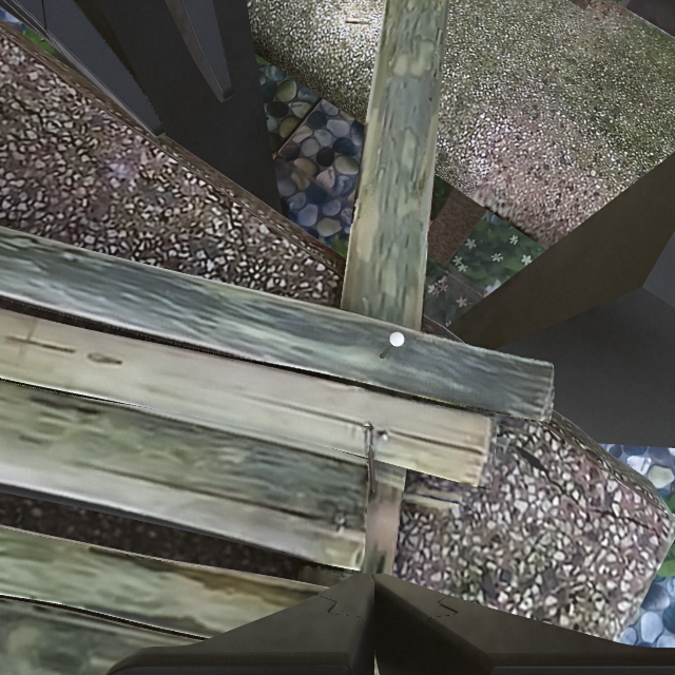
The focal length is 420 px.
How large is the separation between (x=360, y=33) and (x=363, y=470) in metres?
0.493

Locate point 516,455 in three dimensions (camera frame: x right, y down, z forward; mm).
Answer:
(77, 51, 181)

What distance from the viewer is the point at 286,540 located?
0.476 feet

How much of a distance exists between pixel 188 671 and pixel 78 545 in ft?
0.419

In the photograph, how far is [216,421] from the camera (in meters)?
0.154

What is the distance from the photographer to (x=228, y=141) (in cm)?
52.0

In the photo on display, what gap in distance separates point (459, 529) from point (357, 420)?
0.070 meters

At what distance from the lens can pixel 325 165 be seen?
0.861 metres

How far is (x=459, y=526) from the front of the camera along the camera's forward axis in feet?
0.576

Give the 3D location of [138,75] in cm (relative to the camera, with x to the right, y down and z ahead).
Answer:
(-16.7, -22.0, 35.4)

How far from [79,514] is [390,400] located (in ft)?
0.447

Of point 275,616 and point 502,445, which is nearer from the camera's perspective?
point 275,616

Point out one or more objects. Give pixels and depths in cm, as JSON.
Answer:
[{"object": "green bamboo slat panel", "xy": [288, 462], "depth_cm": 15.0}]

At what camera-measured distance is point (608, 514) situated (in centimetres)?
17.7

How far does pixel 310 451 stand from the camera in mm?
152

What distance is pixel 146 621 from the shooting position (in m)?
0.140

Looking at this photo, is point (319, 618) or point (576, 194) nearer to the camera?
point (319, 618)

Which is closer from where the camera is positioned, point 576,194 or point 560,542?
point 560,542
